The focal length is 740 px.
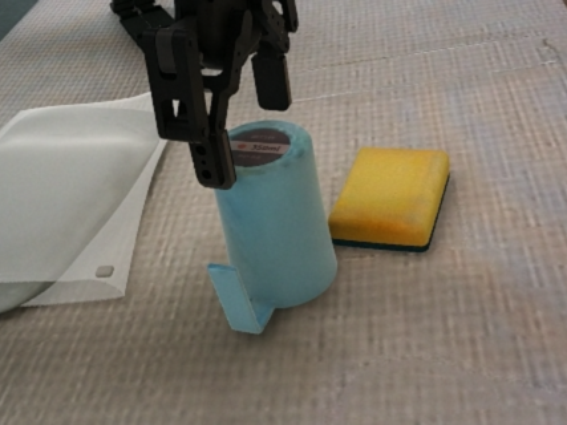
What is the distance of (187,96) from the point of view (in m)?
0.372

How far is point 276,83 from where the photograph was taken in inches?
19.18

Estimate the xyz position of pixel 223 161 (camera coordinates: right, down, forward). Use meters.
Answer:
(-0.034, -0.029, 0.420)

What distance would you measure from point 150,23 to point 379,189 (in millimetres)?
527

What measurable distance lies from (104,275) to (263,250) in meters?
0.126

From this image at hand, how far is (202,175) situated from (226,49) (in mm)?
72

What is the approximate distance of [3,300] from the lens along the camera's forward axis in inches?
21.26

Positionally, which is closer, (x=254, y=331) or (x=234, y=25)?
(x=234, y=25)

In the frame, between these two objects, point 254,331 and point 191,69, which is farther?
point 254,331

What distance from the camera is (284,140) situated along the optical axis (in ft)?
1.543

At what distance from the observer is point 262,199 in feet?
1.487

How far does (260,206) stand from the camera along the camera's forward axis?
45.6 cm

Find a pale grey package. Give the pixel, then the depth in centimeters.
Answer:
[92, 199], 58.6 centimeters

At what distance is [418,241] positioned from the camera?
518 millimetres

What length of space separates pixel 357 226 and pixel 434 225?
0.059 meters

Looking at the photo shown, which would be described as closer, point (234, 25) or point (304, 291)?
point (234, 25)

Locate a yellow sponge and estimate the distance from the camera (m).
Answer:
(392, 191), 0.542 m

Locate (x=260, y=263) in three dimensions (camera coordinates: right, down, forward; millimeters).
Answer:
(-15, 33, 483)

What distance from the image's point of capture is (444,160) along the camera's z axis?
57.2cm
